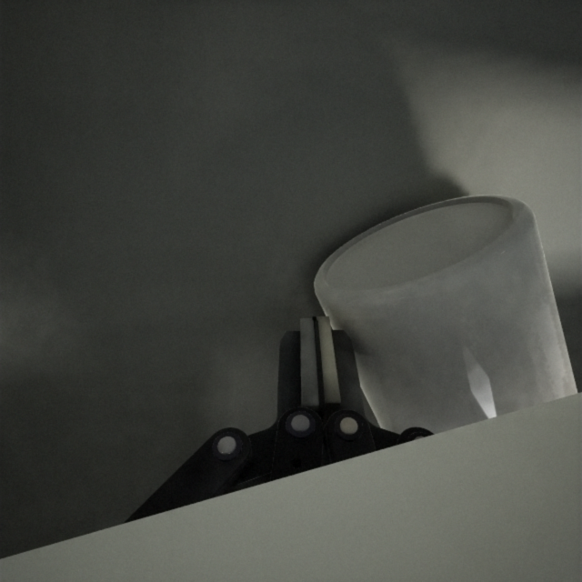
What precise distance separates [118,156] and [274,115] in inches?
2.51

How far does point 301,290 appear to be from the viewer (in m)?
0.177

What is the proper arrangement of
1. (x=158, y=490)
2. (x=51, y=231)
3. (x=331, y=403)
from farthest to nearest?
(x=51, y=231) → (x=331, y=403) → (x=158, y=490)

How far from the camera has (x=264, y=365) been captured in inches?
6.95

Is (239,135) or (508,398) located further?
(239,135)

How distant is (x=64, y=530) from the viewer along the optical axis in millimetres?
156

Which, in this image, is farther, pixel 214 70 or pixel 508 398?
pixel 214 70

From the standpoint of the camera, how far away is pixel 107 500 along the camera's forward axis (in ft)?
0.528

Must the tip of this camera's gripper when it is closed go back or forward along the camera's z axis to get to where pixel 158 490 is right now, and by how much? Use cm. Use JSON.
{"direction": "back", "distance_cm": 5.4}

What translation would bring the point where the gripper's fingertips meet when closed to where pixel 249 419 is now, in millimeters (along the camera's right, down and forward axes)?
(-28, 44, 35)

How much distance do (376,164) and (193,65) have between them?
0.089m

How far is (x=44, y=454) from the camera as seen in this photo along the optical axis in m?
0.148

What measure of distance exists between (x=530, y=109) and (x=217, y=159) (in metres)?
0.177

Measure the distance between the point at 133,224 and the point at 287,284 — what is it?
69 mm

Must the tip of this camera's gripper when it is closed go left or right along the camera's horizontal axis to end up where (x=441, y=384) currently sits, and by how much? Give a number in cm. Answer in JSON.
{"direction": "right", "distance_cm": 3.9}

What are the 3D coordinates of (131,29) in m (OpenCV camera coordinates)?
(-0.056, -0.092, 0.135)

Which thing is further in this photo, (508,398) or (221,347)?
(221,347)

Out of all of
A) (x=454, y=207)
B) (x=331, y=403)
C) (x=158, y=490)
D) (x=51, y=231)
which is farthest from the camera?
(x=454, y=207)

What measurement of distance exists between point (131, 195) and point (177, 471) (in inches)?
3.95

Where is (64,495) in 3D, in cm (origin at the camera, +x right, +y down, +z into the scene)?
(-9.2, 8.2, 15.4)

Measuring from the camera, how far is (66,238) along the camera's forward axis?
13.9 centimetres

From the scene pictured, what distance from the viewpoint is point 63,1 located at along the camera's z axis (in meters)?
0.126

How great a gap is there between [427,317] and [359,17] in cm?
13.6

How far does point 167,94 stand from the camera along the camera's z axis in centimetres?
14.2

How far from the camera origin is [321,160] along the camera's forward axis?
0.556 feet

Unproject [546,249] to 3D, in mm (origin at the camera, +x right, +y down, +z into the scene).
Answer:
(156, -25, 233)

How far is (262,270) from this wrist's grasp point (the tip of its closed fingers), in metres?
0.042
